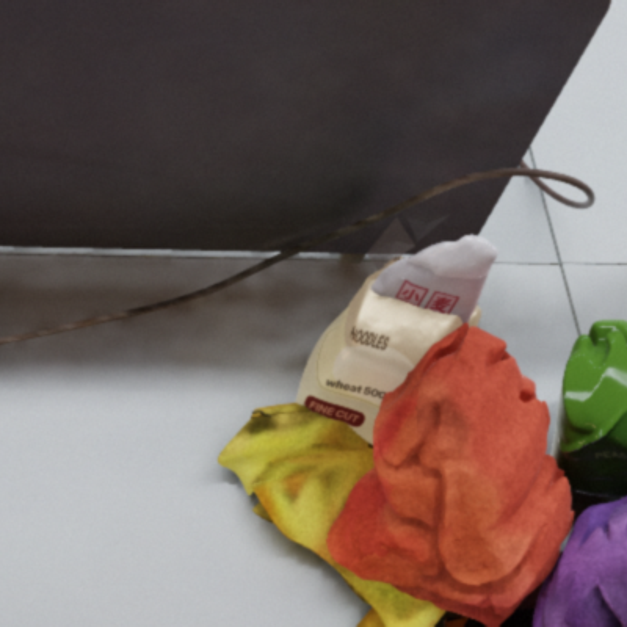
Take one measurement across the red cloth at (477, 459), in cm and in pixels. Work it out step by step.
Actual size ≈ 18.2 cm
Opposite edges: (421, 600), (517, 363)
Apparent size = √((517 - 421)² + (600 - 363)²) = 256 px
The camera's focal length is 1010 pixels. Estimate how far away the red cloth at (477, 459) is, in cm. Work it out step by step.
Distance from the camera = focal length · actual size / apparent size = 1010 · 18.2 / 256 = 71.8 cm
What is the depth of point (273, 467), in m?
0.755
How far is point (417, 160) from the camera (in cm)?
76.5
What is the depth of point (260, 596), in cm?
72.5
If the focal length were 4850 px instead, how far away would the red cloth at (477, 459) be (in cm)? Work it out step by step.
Distance from the camera = focal length · actual size / apparent size = 4850 · 18.2 / 256 = 344.8 cm
